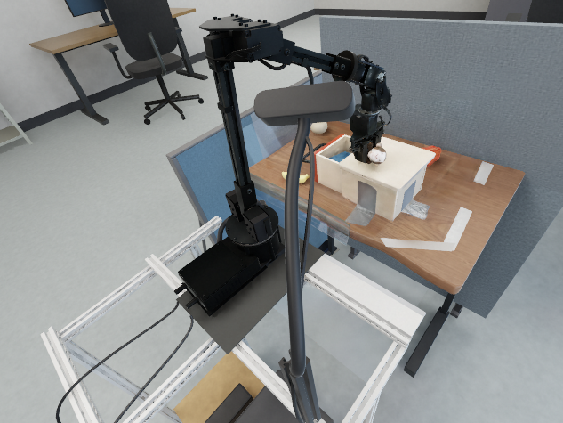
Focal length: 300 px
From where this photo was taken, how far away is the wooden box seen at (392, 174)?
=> 0.603 metres
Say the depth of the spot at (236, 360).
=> 1.018 metres
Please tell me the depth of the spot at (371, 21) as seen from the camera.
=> 0.755 metres
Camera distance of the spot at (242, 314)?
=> 0.506 metres
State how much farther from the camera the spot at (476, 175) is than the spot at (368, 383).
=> 0.288 metres
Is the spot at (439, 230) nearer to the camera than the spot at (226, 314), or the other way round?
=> the spot at (226, 314)
